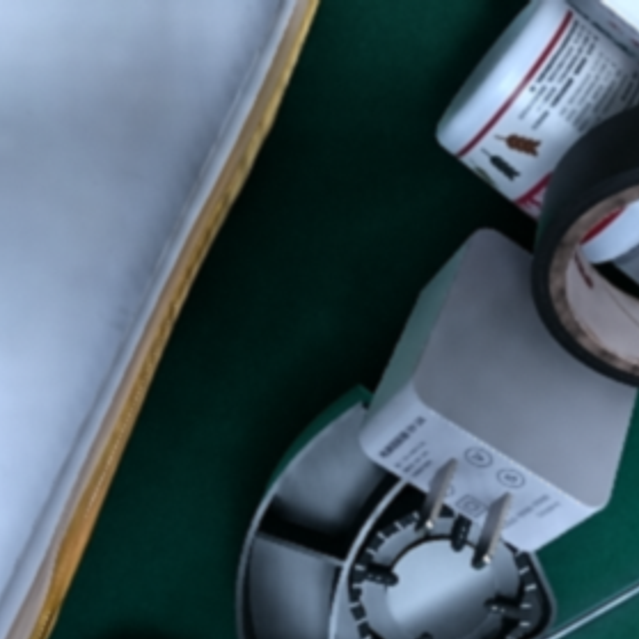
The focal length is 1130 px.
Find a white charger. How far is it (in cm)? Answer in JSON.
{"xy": [463, 392], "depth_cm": 20.8}
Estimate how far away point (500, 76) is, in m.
0.207
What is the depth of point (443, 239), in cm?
24.9
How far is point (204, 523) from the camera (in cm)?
25.9
